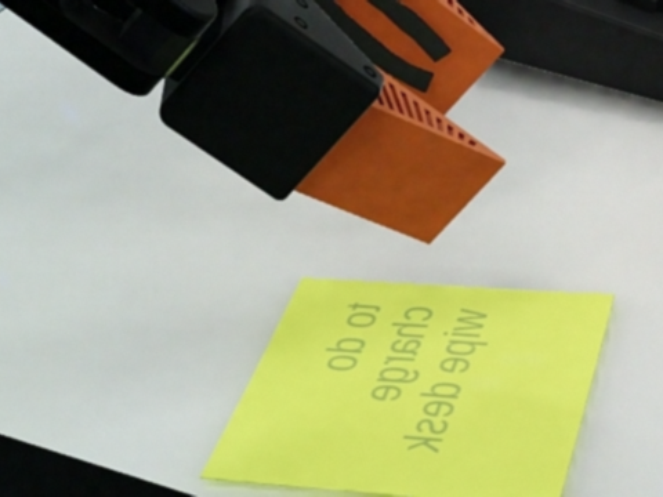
**Question:** What's the extra depth of point (486, 8) beyond point (587, 390)?
**Answer:** ~13.0 cm

**Question:** What's the extra depth of point (502, 89) beyond point (551, 334)?
**Answer:** ~10.9 cm

**Question:** Quick one: depth of point (133, 367)?
**Answer:** ~72.5 cm

**Question:** Compute the depth of point (386, 490) in camera coordinates.
**Answer:** ~66.5 cm

**Question:** Quick check: how far is point (587, 390) from point (502, 89)?
**Answer:** ~14.9 cm

**Question:** What depth would a depth sensor at the camera report for point (420, 384)?
**Answer:** ~69.9 cm

**Question:** Measure how far point (486, 8) and point (133, 367) are from each other.
**Answer:** ~15.2 cm

**Question:** need distance point (386, 490) to point (420, 384)
**Answer:** ~4.1 cm

